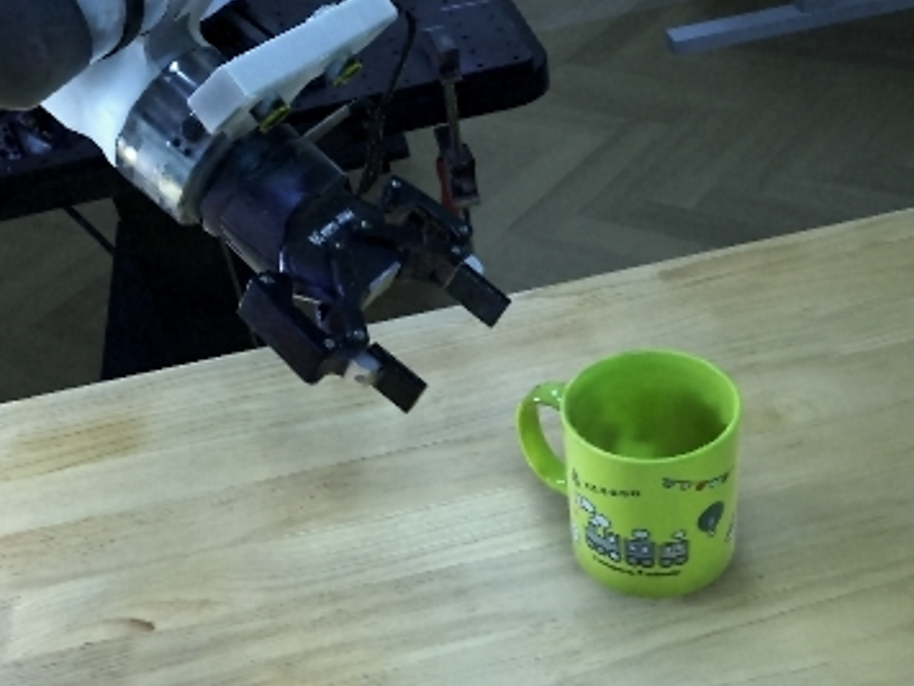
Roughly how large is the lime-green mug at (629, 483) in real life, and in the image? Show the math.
Physical size: about 12.4 cm
Edge pixels: (629, 351), (629, 596)
Size in the image = 596 - 351 = 245 px
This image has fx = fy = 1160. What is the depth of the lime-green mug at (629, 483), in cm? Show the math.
Depth = focal length * physical size / size in the image = 1160 * 12.4 / 245 = 58.7 cm
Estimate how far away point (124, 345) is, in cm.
134.7
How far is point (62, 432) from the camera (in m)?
0.778
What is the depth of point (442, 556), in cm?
63.7
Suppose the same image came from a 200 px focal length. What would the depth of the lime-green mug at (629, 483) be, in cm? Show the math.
Depth = focal length * physical size / size in the image = 200 * 12.4 / 245 = 10.1 cm
